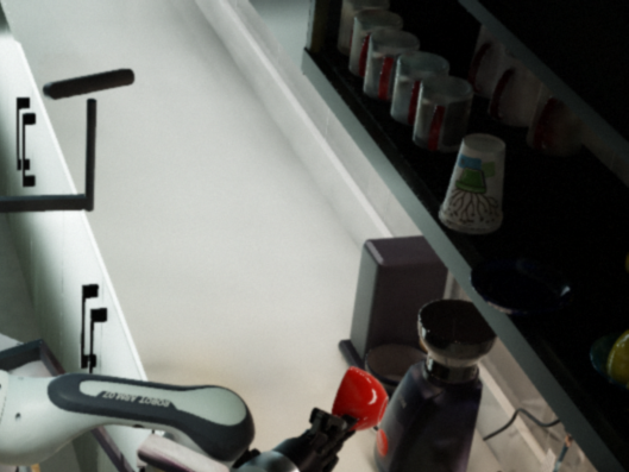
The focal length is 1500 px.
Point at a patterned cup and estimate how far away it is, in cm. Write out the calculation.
Position in the image: (470, 182)
Opposite edges: (471, 228), (475, 133)
Apparent size = sqrt((475 - 471)^2 + (228 - 133)^2) = 95 px
Physical size: about 13.4 cm
Depth = focal length * physical size / apparent size = 1500 * 13.4 / 95 = 211.6 cm
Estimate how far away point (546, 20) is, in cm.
199.0
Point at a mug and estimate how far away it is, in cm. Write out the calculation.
Position in the image: (442, 95)
Opposite edges: (416, 109), (468, 118)
Apparent size = sqrt((468 - 416)^2 + (118 - 109)^2) = 53 px
Physical size: about 8.1 cm
Depth = focal length * physical size / apparent size = 1500 * 8.1 / 53 = 229.2 cm
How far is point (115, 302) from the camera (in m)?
3.144
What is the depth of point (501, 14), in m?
1.995
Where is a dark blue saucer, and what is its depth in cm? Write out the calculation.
Position in the image: (552, 289)
Opposite edges: (472, 286), (573, 286)
Apparent size = 573 - 472 = 101 px
Physical size: about 13.6 cm
Depth = focal length * physical size / apparent size = 1500 * 13.6 / 101 = 202.0 cm
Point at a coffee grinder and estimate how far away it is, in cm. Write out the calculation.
Position in the image: (440, 427)
Opposite edges: (395, 417), (474, 432)
Apparent size = sqrt((474 - 395)^2 + (432 - 417)^2) = 80 px
Physical size: about 14.1 cm
Depth = focal length * physical size / apparent size = 1500 * 14.1 / 80 = 264.4 cm
